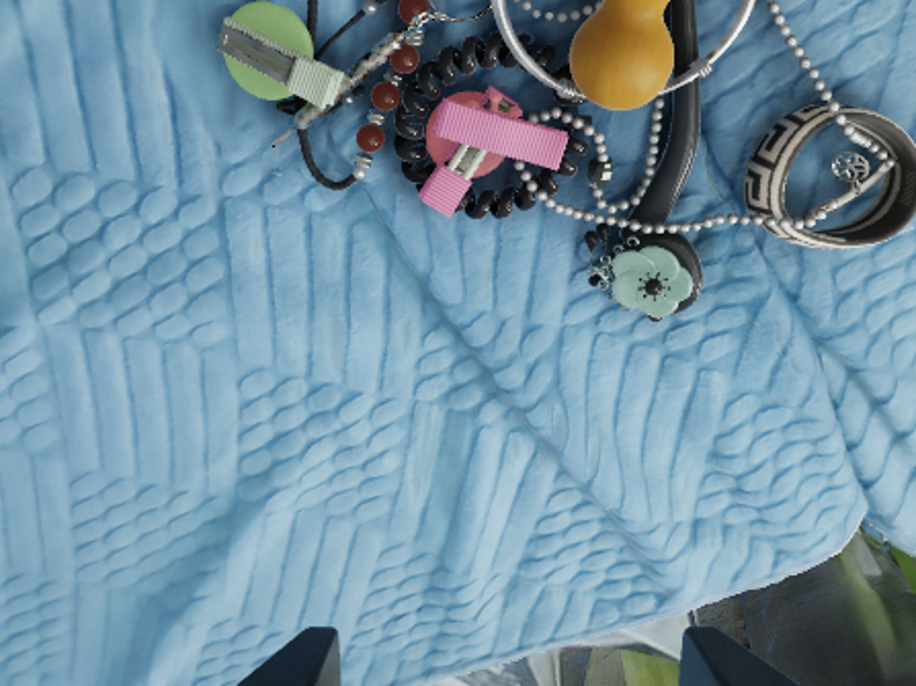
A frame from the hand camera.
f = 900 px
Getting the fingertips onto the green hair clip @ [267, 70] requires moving 6cm to the left, 6cm up and 14cm forward.
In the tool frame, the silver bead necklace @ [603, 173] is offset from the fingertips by 3cm to the right, 3cm up and 15cm forward.
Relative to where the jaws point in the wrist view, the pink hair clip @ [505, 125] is 4cm up.
